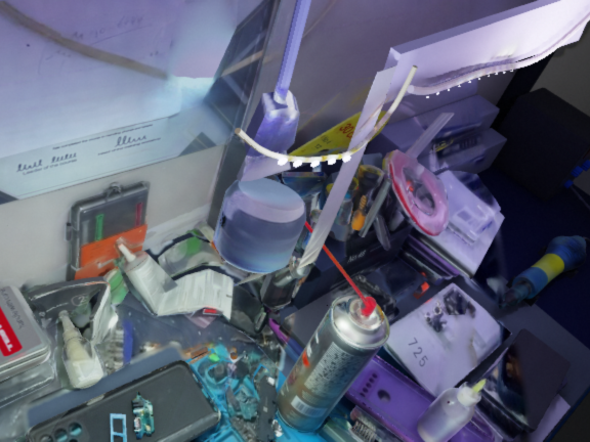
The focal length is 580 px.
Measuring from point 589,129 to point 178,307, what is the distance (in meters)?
0.80

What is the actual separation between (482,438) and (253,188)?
1.482ft

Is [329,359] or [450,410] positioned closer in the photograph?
[329,359]

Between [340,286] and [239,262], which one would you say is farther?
[340,286]

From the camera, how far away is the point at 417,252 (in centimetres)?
84.0

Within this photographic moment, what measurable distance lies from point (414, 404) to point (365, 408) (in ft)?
0.21

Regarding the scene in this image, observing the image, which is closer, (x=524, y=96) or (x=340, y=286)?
(x=340, y=286)

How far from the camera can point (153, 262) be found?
0.66m

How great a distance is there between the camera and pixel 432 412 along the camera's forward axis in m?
0.61

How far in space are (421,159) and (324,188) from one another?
0.30 m

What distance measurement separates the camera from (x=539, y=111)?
104.4cm

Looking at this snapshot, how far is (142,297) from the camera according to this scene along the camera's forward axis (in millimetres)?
657

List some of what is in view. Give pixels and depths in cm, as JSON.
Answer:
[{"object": "desk lamp", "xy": [249, 238], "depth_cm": 36.2}, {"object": "black phone case", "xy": [185, 401], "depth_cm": 58.7}, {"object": "white rectangular slab", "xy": [447, 341], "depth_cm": 72.8}, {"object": "pink round roll", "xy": [411, 195], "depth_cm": 70.6}]

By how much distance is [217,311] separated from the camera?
0.68 metres

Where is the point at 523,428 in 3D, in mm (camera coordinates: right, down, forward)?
(258, 234, 663)

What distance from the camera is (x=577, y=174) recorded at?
1.05 m

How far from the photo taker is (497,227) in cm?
89.0

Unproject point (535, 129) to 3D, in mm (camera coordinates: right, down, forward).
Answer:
(431, -165, 1059)
